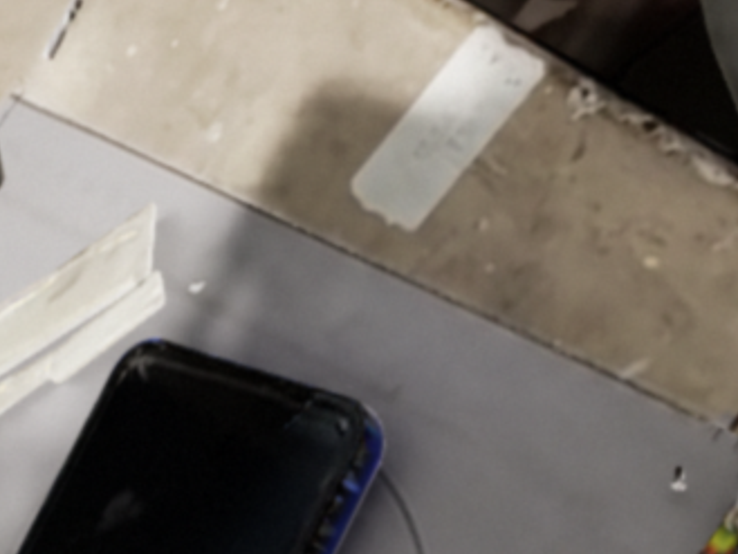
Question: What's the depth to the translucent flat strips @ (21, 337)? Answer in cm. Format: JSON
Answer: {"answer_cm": 57.8}

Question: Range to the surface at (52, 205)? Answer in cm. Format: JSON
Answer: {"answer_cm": 60.3}

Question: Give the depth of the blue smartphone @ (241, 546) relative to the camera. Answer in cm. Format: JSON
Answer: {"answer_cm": 49.6}

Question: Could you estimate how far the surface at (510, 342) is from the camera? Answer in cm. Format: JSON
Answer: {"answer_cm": 49.2}

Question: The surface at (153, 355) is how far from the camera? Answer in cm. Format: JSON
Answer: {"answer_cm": 53.7}

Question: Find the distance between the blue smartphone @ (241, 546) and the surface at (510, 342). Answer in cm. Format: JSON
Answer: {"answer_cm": 6.1}

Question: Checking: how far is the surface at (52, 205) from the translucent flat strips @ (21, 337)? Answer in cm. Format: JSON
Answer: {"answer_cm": 3.8}

